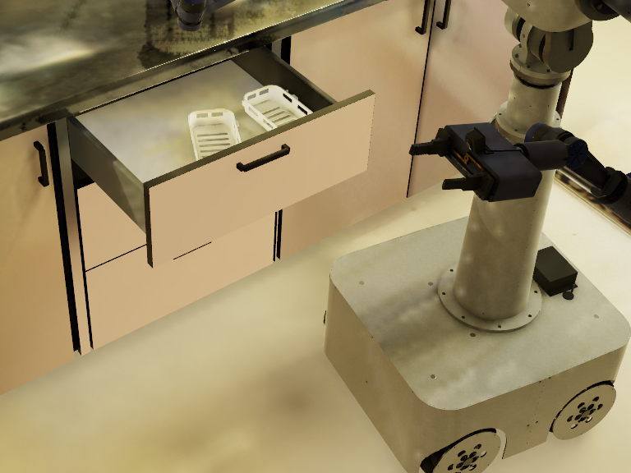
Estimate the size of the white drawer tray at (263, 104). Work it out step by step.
Real size ~ 12.0 cm
Edge pixels: (249, 115), (296, 96)
Apparent size = sqrt((296 - 249)**2 + (115 - 96)**2) = 51 px
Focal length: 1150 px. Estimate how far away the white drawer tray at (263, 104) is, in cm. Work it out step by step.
Distance = focal length * real size / apparent size = 1150 * 12.0 / 51 = 270.6 cm
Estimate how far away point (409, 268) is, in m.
2.85
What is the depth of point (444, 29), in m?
3.09
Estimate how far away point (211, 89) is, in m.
2.80
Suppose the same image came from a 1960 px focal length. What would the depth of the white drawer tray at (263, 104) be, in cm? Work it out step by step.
Distance = focal length * real size / apparent size = 1960 * 12.0 / 51 = 461.2 cm
